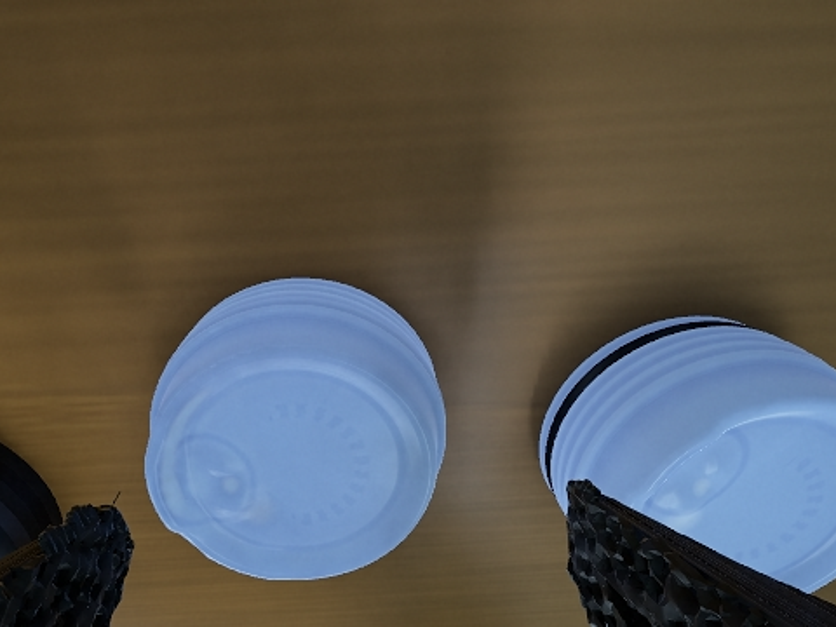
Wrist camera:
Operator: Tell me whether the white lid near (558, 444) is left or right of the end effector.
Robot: Right
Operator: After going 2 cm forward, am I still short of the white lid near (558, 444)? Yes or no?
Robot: Yes
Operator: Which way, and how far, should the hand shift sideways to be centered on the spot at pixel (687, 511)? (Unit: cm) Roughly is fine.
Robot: Right: 9 cm
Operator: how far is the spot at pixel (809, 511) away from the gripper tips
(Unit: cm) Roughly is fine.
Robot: Around 12 cm
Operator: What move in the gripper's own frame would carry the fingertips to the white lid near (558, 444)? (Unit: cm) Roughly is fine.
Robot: Right: 6 cm, then down: 1 cm, then forward: 4 cm
